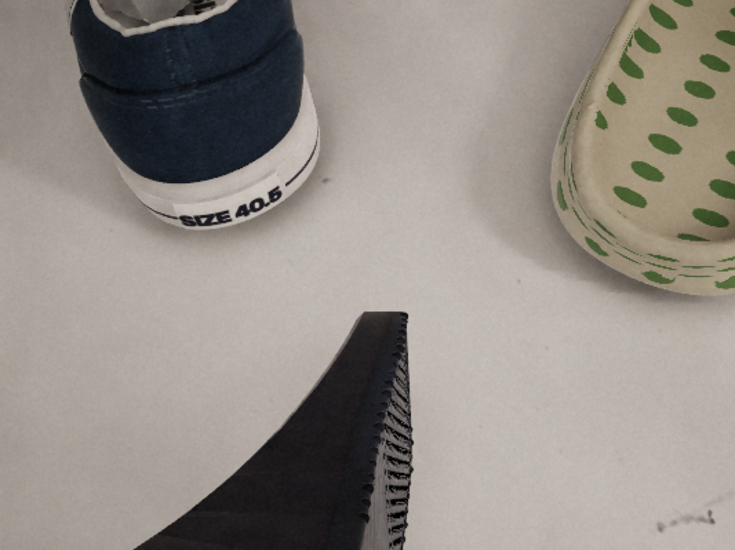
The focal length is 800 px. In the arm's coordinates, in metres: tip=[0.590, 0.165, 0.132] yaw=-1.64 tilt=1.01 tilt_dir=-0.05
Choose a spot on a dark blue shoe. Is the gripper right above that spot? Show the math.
Dark blue shoe: at (248, 130)
Where the gripper would land: (606, 507)
Offset right in the image ~ -0.099 m
Offset up in the image ~ 0.103 m
Image right, in the arm's axes = (cos(yaw), sin(yaw)) = (cos(-1.64), sin(-1.64)) = (-0.069, -0.998)
Image up, in the arm's axes = (-sin(yaw), cos(yaw)) = (0.998, -0.069)
Move = offset right * image right + offset up * image up = -0.099 * (-0.069, -0.998) + 0.103 * (0.998, -0.069) = (0.110, 0.092) m
Goal = tip + move = (0.590, 0.165) + (0.110, 0.092) = (0.700, 0.257) m
Length of the move = sqrt(0.110**2 + 0.092**2) = 0.143 m
Lined up (within 0.02 m)? 0.143 >= 0.02, so no
